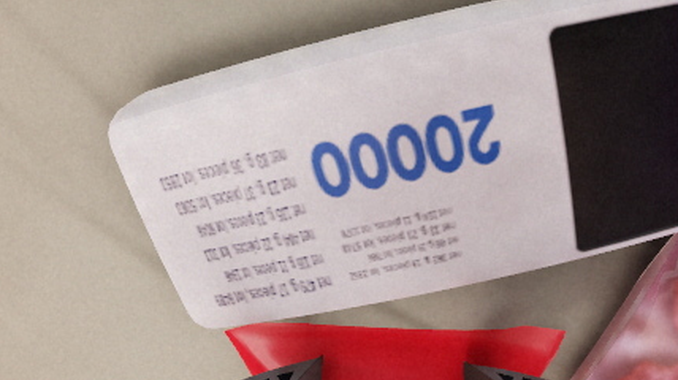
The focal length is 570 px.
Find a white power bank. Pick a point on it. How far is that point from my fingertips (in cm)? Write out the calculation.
Where the fingertips would meet: at (394, 377), depth: about 17.5 cm
White power bank: at (529, 100), depth: about 11.9 cm
Ahead = object depth - fingertip depth = 11.9 - 17.5 = -5.6 cm
Right of the fingertips: about 2.9 cm
Down from the fingertips: about -8.5 cm
Straight-line distance = sqrt(ahead^2 + right^2 + down^2) = sqrt((-5.6)^2 + 2.9^2 + (-8.5)^2) = 10.6 cm
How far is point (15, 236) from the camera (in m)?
0.168
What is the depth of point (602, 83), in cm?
11.8
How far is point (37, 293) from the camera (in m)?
0.177
